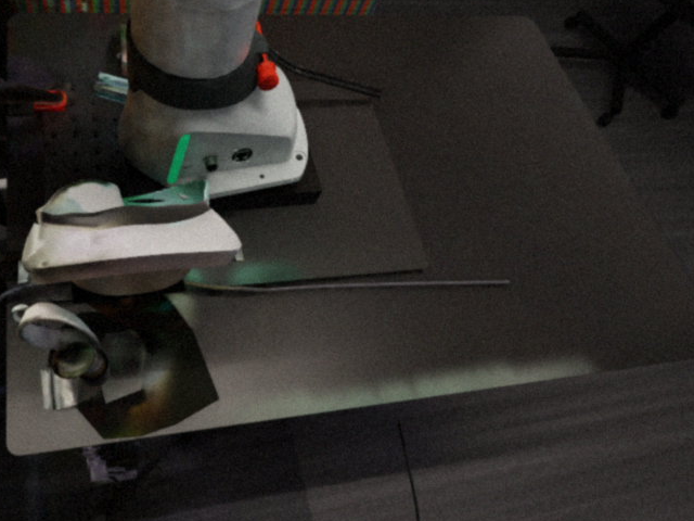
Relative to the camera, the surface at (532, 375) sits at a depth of 26.1 in.
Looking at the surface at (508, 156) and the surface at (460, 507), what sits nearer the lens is the surface at (508, 156).
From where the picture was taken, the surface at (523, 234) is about 30.0 in away.
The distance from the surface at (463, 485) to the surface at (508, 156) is 40.5 in.
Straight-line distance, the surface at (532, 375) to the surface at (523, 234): 7.8 in.
